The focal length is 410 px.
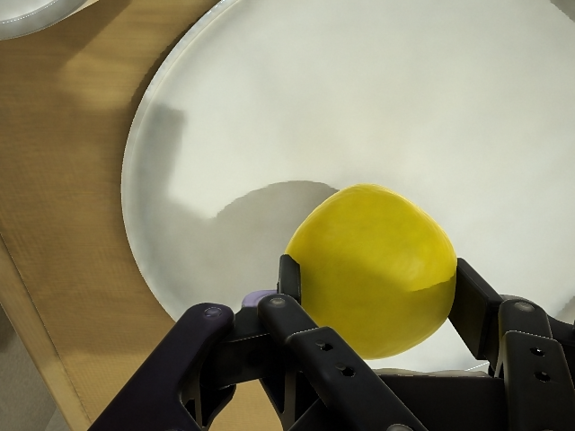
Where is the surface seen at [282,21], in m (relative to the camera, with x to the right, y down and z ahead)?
(-0.002, -0.079, 0.167)

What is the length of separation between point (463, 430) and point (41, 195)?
0.752 ft

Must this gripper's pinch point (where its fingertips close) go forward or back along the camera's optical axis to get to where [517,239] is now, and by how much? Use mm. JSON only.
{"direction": "forward", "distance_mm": 54}

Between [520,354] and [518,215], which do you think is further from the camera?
[518,215]

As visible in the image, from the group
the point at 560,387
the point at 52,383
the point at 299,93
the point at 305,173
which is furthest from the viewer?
the point at 52,383

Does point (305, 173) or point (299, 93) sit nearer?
point (299, 93)

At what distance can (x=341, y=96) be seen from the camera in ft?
0.60

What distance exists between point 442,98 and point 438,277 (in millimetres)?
85

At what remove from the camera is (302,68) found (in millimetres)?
178

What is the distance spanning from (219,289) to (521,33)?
0.20 meters

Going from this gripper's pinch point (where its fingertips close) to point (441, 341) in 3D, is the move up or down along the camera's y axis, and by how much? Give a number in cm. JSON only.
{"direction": "down", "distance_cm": 6.0}

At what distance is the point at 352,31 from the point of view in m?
0.17

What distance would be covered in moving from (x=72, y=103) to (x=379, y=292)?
0.17 meters

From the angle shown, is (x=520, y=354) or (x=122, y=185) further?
(x=122, y=185)

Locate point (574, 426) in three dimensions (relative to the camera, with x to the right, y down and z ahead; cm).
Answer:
(5.0, 3.7, 7.2)

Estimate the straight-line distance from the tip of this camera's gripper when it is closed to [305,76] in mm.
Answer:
89

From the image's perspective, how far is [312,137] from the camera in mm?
196

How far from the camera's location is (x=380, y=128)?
0.629ft

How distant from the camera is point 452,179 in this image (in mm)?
205

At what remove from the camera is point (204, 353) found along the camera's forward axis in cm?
10.1

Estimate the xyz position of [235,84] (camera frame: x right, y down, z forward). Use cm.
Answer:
(-2.3, -5.8, 18.3)

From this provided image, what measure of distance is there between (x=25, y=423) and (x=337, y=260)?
49.4 cm

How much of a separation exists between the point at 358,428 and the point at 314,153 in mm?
145

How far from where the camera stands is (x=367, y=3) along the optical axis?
0.16 metres

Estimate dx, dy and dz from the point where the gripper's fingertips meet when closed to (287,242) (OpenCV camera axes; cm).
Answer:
(-3.4, -0.8, 6.1)

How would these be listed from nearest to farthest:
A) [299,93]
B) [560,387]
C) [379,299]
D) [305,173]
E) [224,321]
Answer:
1. [560,387]
2. [224,321]
3. [379,299]
4. [299,93]
5. [305,173]

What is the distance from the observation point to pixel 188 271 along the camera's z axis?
24.6 cm
